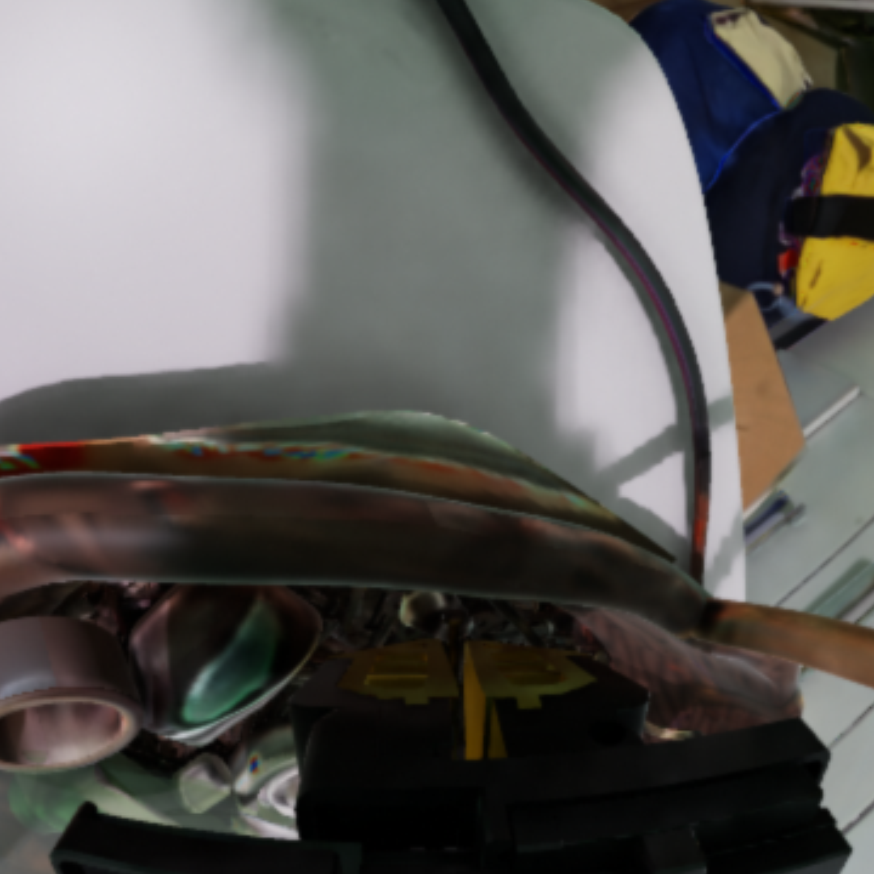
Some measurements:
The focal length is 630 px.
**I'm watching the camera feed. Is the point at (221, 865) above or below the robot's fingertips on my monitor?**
below

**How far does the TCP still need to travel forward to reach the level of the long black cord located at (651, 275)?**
0.006 m

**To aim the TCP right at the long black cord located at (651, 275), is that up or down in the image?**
up

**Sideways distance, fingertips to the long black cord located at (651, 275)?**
right: 0.048 m

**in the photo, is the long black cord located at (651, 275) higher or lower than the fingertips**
higher

